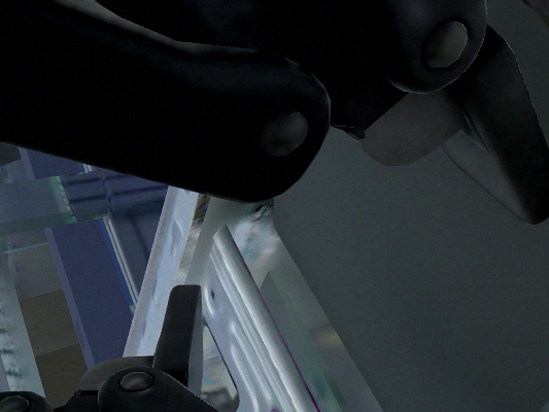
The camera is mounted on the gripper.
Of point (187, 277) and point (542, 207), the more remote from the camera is point (187, 277).
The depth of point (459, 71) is 7 cm.
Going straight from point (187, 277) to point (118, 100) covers 23 cm.
